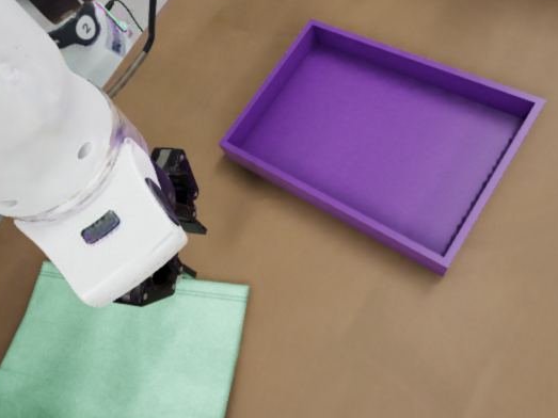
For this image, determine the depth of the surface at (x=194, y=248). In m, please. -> 0.54
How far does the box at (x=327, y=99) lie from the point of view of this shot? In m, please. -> 0.57
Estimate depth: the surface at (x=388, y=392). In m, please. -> 0.44
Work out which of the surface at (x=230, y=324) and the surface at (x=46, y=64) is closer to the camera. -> surface at (x=46, y=64)
